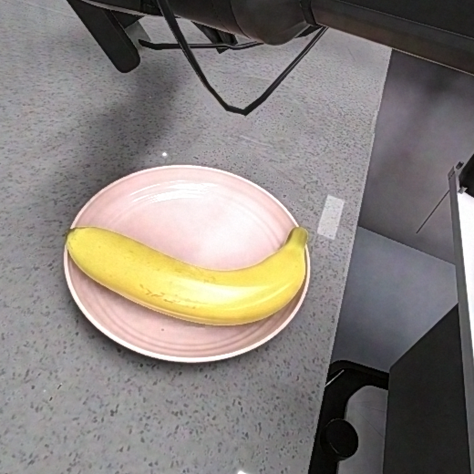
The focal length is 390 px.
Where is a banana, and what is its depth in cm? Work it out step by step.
Location: (191, 300)
Edge pixels: (88, 275), (304, 276)
Size in the image = √((304 - 88)² + (276 - 275)²) = 216 px
Real size ≈ 15.2 cm
Distance = focal length · real size / size in the image = 390 · 15.2 / 216 = 27.4 cm
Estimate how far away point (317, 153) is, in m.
0.481
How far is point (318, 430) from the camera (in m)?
0.836
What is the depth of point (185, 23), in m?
0.683
